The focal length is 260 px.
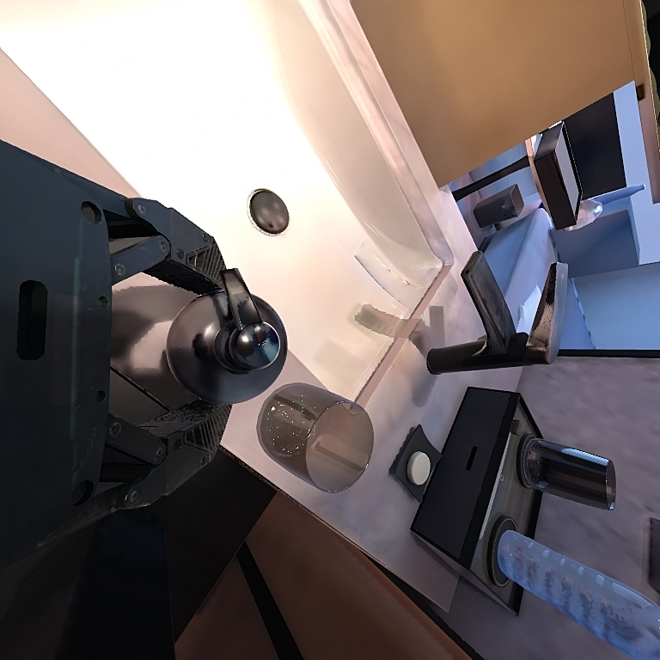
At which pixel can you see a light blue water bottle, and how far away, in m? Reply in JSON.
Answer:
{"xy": [553, 574], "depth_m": 0.304}

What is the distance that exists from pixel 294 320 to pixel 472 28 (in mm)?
442

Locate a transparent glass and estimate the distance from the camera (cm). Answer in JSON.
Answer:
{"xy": [583, 470], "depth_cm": 36.1}

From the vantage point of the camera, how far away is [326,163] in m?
0.475

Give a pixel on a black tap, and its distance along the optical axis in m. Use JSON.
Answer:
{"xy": [479, 284], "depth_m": 0.271}

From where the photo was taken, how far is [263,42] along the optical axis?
392mm

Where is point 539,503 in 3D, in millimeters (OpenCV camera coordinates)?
(364, 301, 445)

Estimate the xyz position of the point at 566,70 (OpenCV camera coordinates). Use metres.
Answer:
(0.281, -0.307, 0.303)

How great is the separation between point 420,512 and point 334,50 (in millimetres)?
697

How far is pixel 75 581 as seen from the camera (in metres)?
0.346

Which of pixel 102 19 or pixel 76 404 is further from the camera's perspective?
pixel 102 19

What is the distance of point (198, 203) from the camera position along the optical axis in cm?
35.3

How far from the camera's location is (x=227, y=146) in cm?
37.7

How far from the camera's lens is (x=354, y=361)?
0.411 m

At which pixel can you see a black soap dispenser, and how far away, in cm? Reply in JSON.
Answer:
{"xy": [239, 333], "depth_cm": 11.4}

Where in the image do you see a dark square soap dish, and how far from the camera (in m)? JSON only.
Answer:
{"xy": [418, 437], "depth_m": 0.387}

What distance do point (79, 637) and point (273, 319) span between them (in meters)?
0.431

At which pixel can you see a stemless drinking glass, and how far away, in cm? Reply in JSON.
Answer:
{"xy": [336, 445], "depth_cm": 25.5}

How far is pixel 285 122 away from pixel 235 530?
0.931 metres

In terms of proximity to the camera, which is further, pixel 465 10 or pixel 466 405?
pixel 466 405

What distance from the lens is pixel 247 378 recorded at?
14.4 centimetres

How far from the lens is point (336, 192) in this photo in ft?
1.606

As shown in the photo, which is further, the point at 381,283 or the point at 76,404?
the point at 381,283
